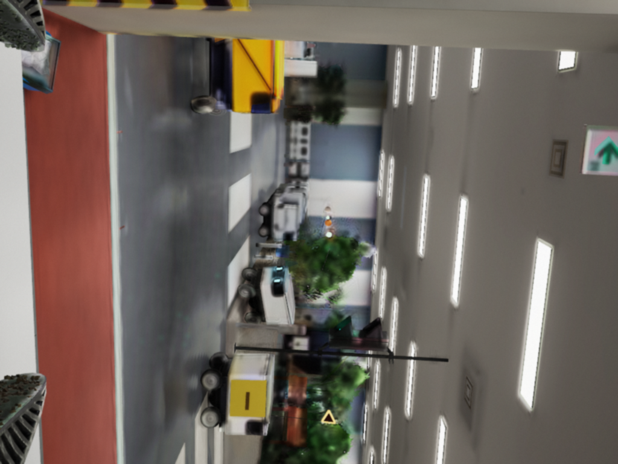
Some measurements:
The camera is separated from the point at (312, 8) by 198.7 centimeters.
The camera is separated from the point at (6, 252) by 51.5 centimeters.
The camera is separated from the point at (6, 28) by 15.1 centimeters.
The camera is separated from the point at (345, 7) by 196.1 centimeters.
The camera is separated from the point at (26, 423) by 15.3 centimeters.
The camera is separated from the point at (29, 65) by 191.0 centimeters.
